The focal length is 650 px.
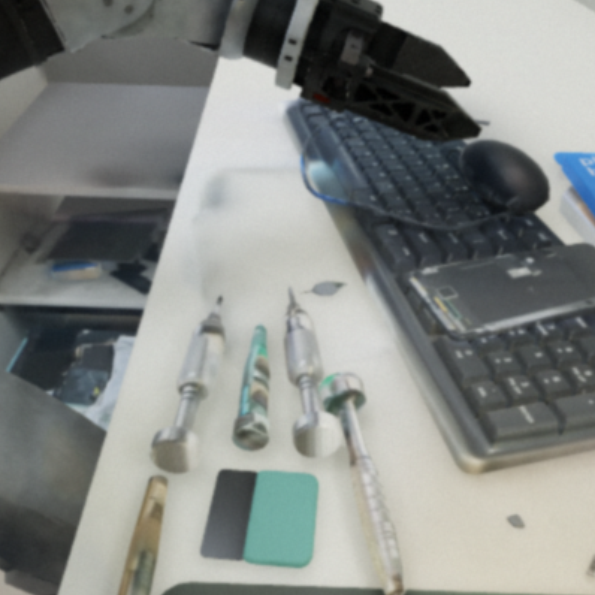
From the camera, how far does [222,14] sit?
36.9 centimetres

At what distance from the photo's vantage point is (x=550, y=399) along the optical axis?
13.01 inches

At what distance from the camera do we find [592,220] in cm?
46.8

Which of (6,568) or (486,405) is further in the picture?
(6,568)

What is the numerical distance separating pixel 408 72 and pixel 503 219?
0.409 feet

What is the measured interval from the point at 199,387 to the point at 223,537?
0.078 meters

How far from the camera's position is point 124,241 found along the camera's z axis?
4.167 feet

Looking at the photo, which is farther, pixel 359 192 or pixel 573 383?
pixel 359 192

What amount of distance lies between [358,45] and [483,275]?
156 millimetres

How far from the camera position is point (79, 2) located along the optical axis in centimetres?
32.8

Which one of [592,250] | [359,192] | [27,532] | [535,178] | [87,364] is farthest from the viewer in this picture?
[87,364]

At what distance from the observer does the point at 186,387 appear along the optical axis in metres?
0.334

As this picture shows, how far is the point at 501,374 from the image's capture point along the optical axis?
1.117ft

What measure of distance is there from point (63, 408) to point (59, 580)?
0.110m

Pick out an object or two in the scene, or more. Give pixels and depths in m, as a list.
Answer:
- phone screen assembly (464, 290): 0.385 m
- black keyboard (503, 395): 0.333 m

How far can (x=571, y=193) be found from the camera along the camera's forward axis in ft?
1.634

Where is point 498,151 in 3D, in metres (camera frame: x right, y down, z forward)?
(0.150, -0.108, 0.477)

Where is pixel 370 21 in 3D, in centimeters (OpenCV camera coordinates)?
(4.1, -15.4, 35.8)
